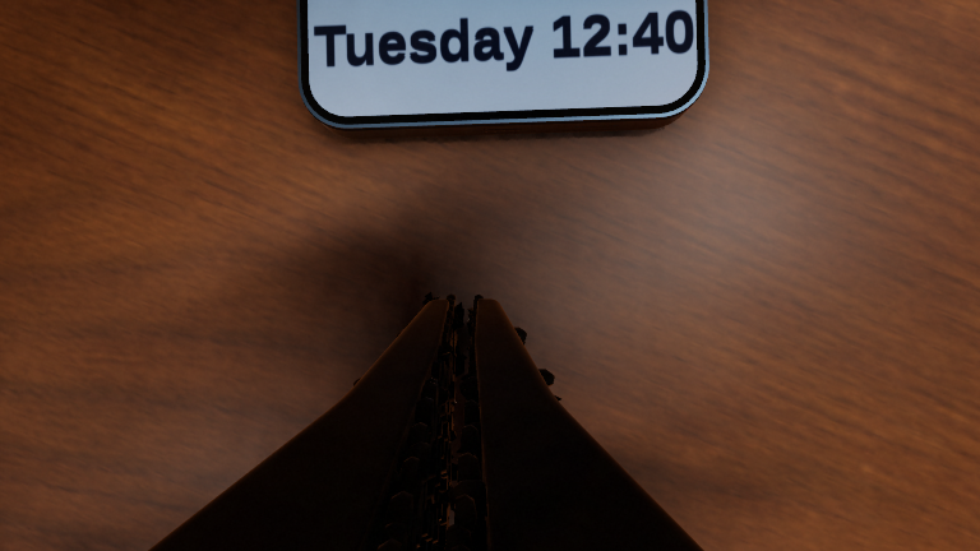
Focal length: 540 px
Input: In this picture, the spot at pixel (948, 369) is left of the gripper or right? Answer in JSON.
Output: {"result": "right"}
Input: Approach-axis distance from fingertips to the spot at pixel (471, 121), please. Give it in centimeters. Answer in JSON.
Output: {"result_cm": 3}
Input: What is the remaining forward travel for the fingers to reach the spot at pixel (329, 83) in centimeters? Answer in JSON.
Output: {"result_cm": 3}
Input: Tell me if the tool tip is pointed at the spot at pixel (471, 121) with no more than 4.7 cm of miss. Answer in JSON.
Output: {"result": true}
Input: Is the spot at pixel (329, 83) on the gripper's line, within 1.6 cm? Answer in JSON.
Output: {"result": false}
